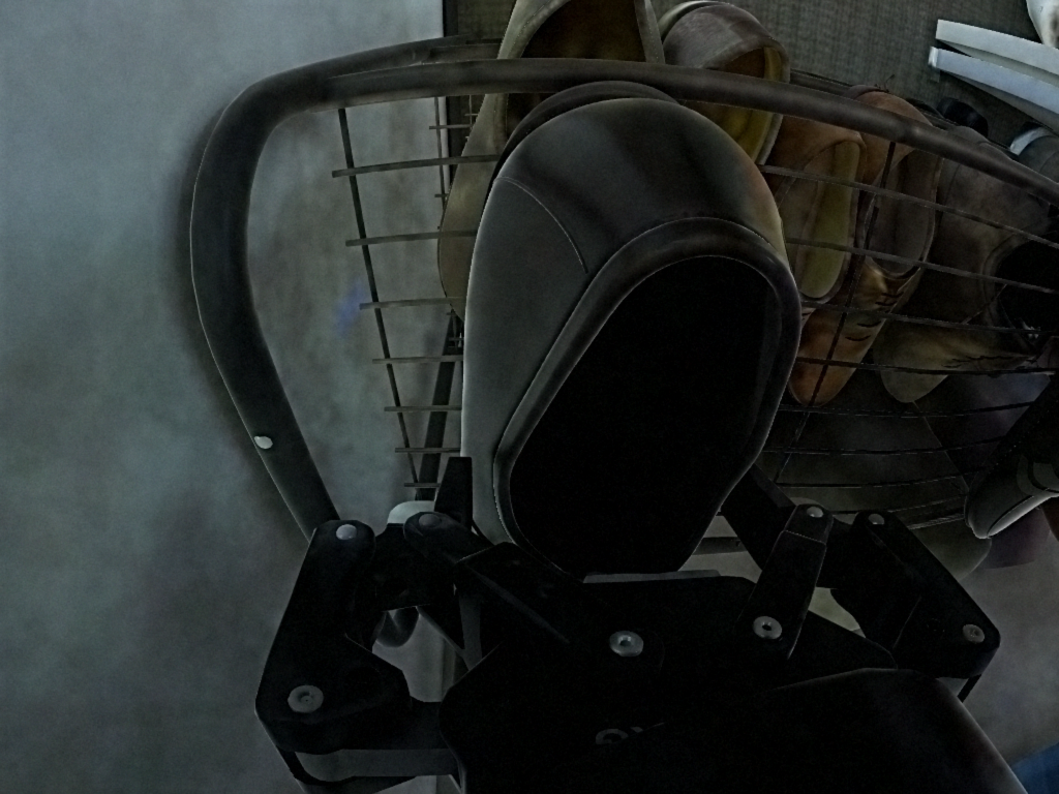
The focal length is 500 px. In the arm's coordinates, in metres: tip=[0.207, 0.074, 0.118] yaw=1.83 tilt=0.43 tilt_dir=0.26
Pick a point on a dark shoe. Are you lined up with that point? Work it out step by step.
Dark shoe: at (584, 386)
Spot straight below the gripper: (590, 410)
Gap right in the picture ≈ -0.004 m
Gap up in the picture ≈ 0.016 m
Picture right, in the arm's axes = (cos(yaw), sin(yaw)) = (cos(1.83), sin(1.83)) = (-0.256, 0.967)
Picture up, in the arm's axes = (-sin(yaw), cos(yaw)) = (-0.967, -0.256)
Move = gap right × picture right + gap up × picture up = -0.004 × (-0.256, 0.967) + 0.016 × (-0.967, -0.256) = (-0.014, -0.008) m
Goal = tip + move = (0.207, 0.074) + (-0.014, -0.008) = (0.193, 0.066) m
Distance to move = √((-0.014)² + (-0.008)²) = 0.016 m
Lined up (within 0.02 m)? 0.016 < 0.02, so yes
